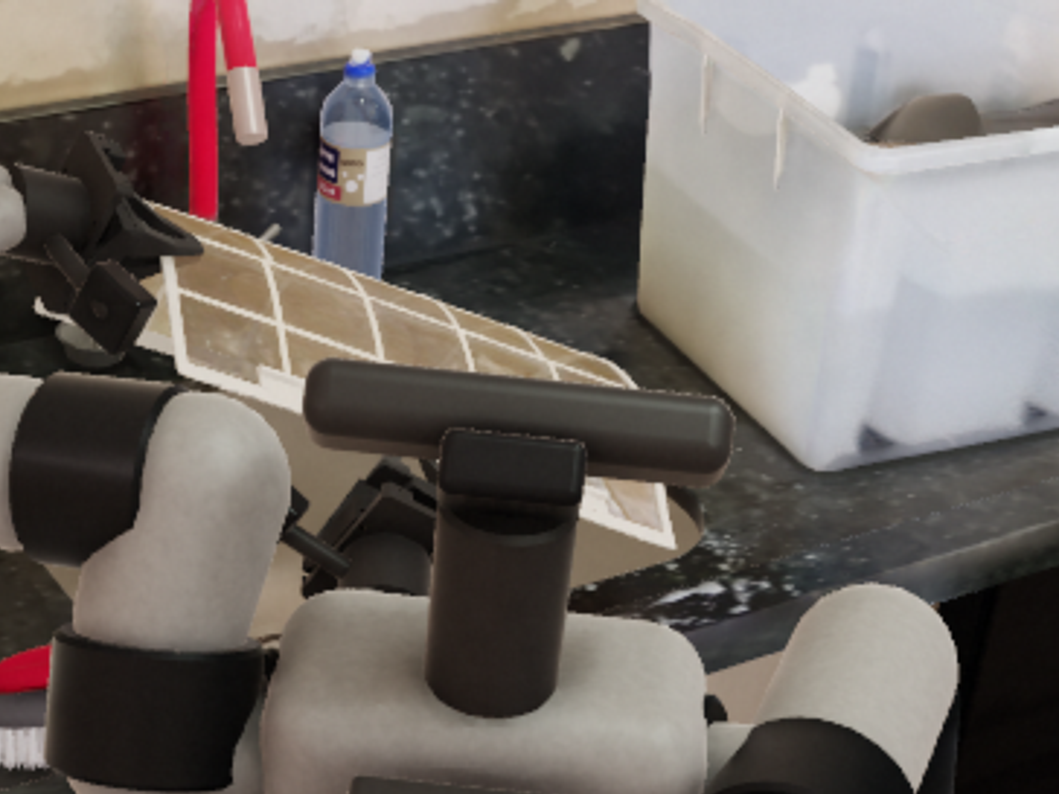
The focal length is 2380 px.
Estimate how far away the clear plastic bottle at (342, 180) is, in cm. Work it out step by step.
Real size ≈ 5.7 cm
Opposite edges: (317, 179), (386, 183)
Size in pixels = √((386 − 317)² + (183 − 179)²) = 69 px
Depth = focal length × real size / size in pixels = 2380 × 5.7 / 69 = 196.6 cm
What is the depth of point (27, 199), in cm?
145.0
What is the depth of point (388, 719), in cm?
103.2
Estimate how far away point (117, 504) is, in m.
1.029
